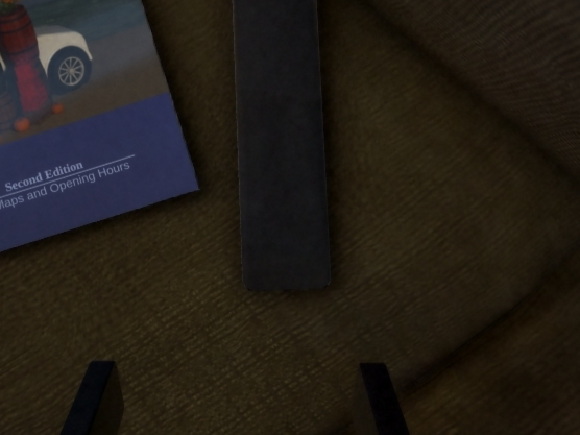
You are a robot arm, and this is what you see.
Prompt: Looking at this photo, what's the depth of the black remote control at (267, 200)? (Unit: mm) Format: JSON
Response: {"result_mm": 211}

Prompt: distance from camera to the surface at (45, 131)? (Unit: mm) Format: JSON
Response: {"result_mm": 207}

Prompt: Range to the surface at (217, 410)? (Unit: mm) Format: JSON
Response: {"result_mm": 231}

Prompt: Is the surface at (112, 70) or the surface at (578, 208) the nearer one? Format: JSON
Response: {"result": "surface at (112, 70)"}

